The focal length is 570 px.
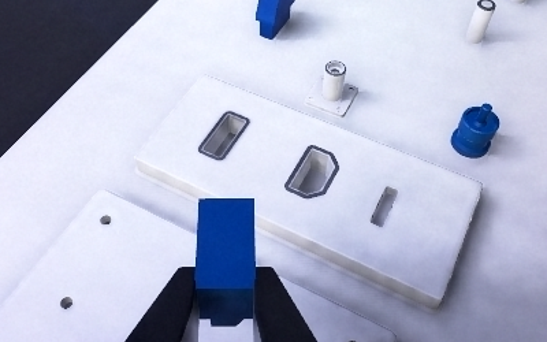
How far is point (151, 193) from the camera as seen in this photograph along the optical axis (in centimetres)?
20.7

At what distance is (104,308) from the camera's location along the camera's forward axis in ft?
0.566

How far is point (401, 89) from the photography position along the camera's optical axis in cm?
24.0

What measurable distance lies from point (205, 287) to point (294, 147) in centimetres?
10.6

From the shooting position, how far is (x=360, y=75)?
24.5cm

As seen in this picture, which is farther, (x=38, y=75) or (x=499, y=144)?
(x=38, y=75)

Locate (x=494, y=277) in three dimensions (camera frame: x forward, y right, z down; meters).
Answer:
(0.192, 0.073, 0.035)

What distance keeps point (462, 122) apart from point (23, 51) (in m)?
0.197

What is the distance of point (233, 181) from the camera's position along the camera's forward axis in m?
0.201

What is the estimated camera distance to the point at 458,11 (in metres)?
0.271

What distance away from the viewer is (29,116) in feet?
0.775

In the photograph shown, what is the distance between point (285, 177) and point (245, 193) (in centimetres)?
1.6

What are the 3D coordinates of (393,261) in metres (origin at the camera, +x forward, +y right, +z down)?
(0.184, 0.038, 0.029)

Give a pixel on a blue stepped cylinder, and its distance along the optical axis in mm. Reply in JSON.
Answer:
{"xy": [473, 118], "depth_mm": 214}

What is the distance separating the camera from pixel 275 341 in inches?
3.79

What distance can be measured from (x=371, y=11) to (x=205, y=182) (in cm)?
12.7

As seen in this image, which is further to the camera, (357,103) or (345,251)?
(357,103)

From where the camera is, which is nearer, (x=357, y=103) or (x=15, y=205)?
(x=15, y=205)
